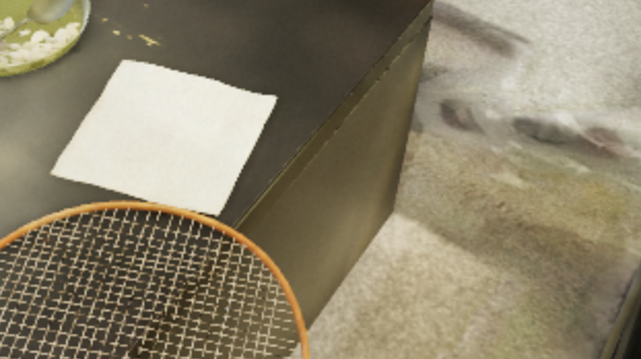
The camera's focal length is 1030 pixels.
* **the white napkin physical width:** 164 mm
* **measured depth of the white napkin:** 1013 mm
